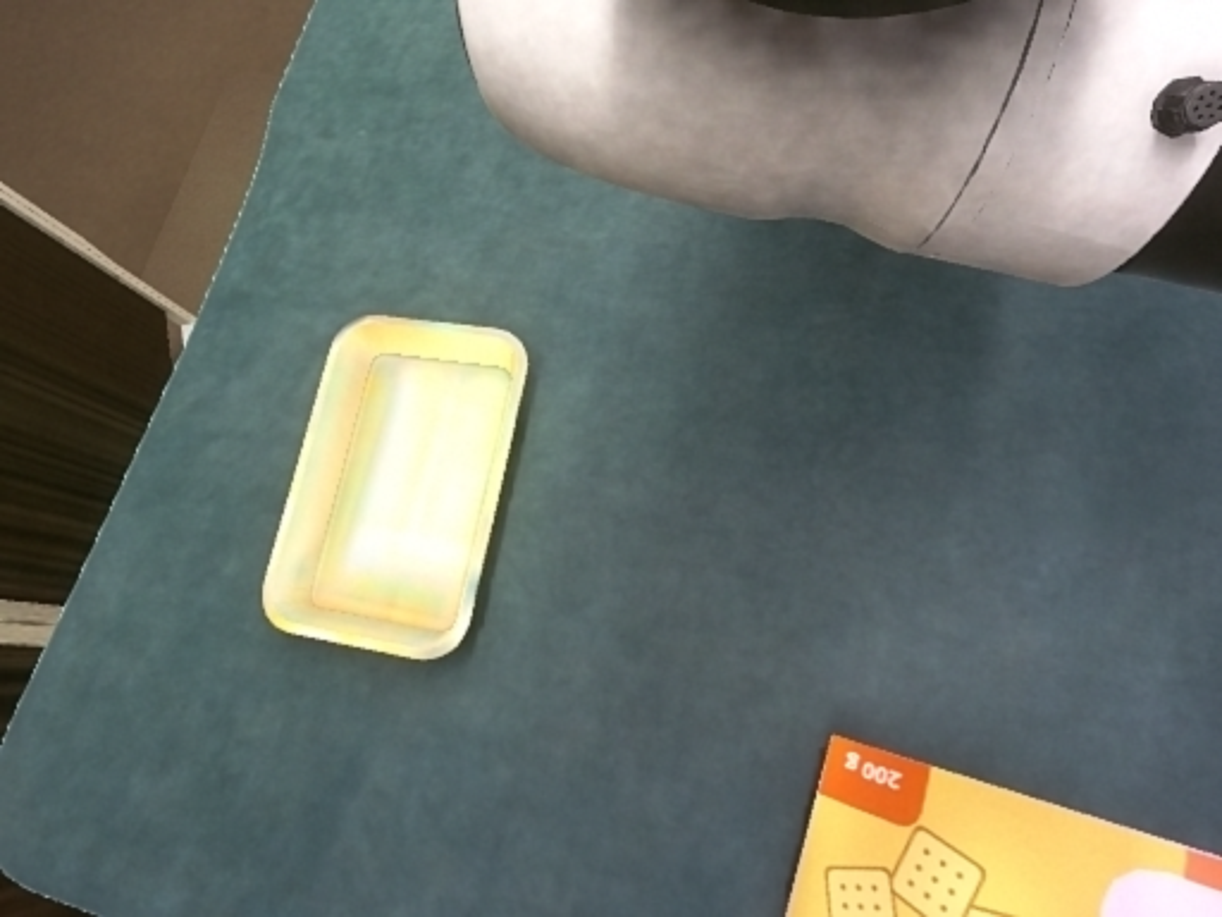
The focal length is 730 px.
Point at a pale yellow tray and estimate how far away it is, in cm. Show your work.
Pixel: (385, 536)
Edges: (357, 647), (430, 322)
Size in the image = sqrt((430 - 357)^2 + (647 - 322)^2) = 333 px
True size ≈ 19.1 cm
Distance = focal length * true size / size in the image = 730 * 19.1 / 333 = 41.9 cm
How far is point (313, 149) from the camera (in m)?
0.52
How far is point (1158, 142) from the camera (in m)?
0.15
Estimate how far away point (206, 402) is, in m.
0.47
